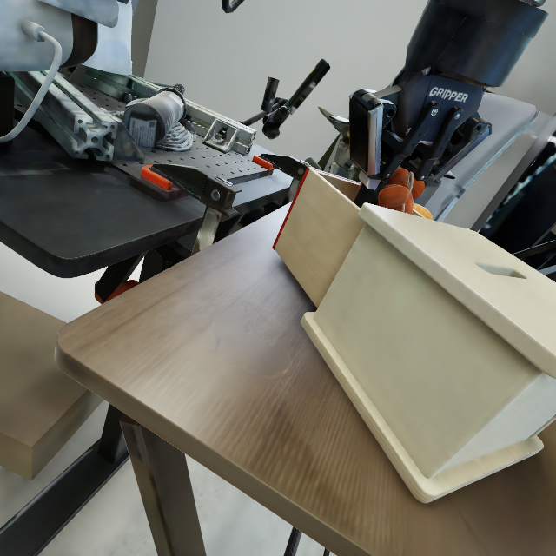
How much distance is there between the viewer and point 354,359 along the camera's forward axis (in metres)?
0.251

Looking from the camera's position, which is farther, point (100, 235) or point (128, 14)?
point (128, 14)

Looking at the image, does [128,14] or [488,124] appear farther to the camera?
[128,14]

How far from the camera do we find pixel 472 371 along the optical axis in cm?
18.3

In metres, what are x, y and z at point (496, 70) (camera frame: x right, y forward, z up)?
(0.144, 0.237, 0.137)

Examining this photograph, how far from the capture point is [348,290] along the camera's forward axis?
0.260 metres

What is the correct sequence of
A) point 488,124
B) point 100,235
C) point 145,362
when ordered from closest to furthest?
point 145,362 → point 100,235 → point 488,124

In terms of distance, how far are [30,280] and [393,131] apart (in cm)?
131.2

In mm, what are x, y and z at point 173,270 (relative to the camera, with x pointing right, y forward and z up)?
(-84, 289, 6)

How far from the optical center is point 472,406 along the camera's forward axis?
0.595ft

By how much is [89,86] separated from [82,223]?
44.4 centimetres

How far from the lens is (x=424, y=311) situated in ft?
0.682

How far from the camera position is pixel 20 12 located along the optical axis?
0.887 feet

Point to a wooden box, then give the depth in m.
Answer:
(400, 335), 0.220 m

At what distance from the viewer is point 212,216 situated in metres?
0.366

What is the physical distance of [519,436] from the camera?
24.8 centimetres

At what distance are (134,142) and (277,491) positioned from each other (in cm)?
36.0
